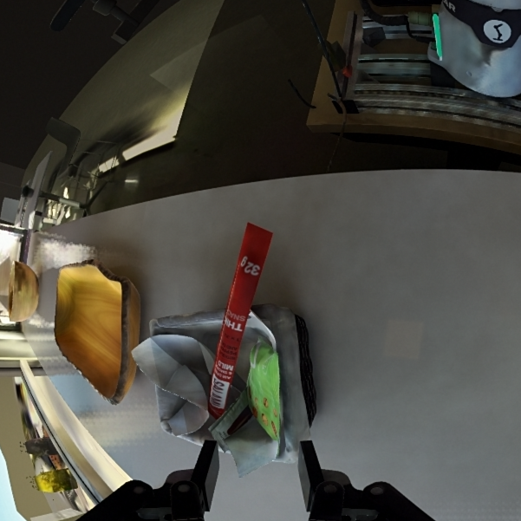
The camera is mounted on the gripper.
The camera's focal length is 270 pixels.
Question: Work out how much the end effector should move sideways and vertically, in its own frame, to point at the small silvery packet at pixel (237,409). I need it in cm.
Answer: 2.1 cm to the left, then 3.4 cm down

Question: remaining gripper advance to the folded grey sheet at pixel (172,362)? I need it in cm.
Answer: ~17.6 cm

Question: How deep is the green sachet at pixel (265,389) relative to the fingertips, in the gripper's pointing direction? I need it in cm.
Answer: ~7.3 cm

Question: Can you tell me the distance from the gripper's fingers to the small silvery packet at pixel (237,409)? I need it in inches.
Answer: ~4.8 in

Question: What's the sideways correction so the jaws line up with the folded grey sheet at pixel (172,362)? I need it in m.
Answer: 0.107 m to the left

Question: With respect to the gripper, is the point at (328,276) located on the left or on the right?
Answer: right

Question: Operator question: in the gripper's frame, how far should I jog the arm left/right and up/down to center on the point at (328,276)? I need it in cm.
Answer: 7.6 cm to the right, then 9.9 cm up

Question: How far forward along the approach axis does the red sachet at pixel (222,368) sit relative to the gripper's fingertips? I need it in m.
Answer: ~0.119 m

